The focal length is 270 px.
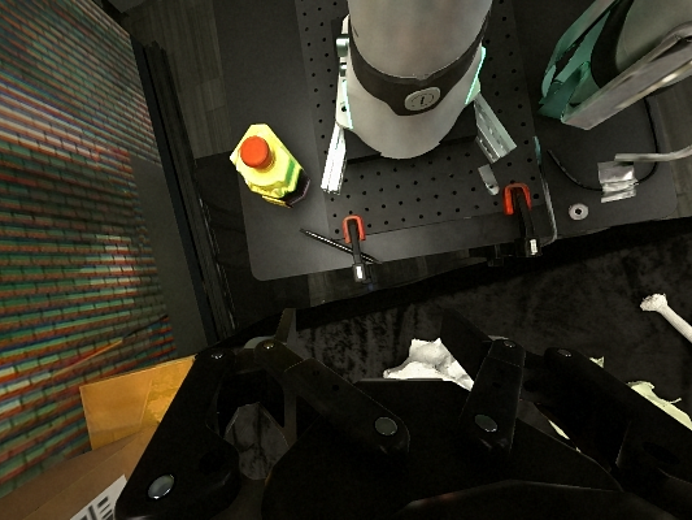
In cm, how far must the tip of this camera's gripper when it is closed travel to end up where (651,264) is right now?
46.3

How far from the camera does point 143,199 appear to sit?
1.121 m

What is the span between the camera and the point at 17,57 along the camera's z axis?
2.590ft

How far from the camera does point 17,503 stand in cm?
35.8

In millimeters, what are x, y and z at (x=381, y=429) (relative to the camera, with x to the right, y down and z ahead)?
(8, 41, 66)

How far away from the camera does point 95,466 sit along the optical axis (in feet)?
1.276

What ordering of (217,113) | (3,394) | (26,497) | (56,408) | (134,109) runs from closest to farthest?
(26,497) < (3,394) < (56,408) < (134,109) < (217,113)

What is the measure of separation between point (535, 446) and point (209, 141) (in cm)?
174.8

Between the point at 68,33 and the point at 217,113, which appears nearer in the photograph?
the point at 68,33

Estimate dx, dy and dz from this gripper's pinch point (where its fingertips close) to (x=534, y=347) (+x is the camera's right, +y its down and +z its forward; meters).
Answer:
(0.262, 0.096, 0.242)

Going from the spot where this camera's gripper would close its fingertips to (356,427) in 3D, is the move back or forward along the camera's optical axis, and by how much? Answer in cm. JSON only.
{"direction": "back", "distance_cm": 10.4}

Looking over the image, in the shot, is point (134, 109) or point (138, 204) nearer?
point (138, 204)

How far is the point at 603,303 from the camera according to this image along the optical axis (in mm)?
402

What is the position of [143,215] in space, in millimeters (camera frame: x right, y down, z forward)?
(-888, -194, 1097)

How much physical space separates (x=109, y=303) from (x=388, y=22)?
1.120 metres

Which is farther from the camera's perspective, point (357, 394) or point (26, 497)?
point (26, 497)

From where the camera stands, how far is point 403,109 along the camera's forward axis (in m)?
0.273

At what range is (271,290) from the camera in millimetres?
1342

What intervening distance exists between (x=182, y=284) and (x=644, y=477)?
1419 mm

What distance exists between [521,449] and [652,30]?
33.6 cm

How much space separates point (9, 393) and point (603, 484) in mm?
1031

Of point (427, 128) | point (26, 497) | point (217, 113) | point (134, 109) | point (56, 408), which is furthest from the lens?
point (217, 113)

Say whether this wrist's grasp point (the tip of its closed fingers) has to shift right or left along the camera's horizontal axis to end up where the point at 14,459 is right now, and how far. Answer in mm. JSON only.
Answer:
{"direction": "left", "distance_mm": 769}

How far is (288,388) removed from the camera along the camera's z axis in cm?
8.7

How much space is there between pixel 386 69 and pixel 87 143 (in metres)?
1.269

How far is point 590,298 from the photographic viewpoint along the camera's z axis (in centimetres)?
40.4

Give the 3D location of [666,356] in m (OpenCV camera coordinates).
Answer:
(0.431, 0.131, 0.392)
